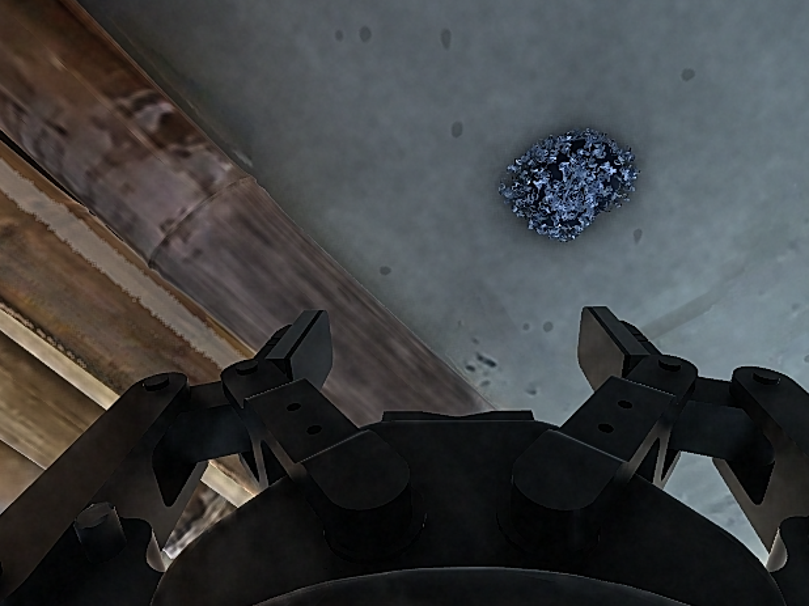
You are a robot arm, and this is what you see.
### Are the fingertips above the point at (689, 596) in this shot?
yes

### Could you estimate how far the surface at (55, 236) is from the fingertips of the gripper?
246 mm

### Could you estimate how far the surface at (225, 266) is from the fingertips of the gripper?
149 mm

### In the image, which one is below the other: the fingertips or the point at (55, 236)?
the fingertips

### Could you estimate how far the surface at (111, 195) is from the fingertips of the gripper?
197 mm

